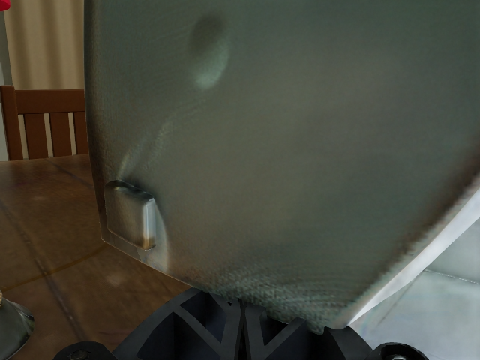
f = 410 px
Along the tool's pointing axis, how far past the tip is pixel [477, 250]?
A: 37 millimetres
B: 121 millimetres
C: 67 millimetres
B

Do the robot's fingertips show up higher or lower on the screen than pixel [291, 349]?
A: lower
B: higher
B

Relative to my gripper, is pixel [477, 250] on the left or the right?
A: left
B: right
B

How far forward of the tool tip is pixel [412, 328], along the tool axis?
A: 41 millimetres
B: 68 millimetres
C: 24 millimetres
B

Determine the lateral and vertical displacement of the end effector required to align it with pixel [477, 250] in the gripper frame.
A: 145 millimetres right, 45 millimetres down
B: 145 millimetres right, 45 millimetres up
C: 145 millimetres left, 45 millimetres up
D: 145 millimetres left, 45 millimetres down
A

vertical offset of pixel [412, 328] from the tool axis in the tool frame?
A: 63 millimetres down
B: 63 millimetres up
A

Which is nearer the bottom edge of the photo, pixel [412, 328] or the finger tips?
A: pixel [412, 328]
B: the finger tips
A

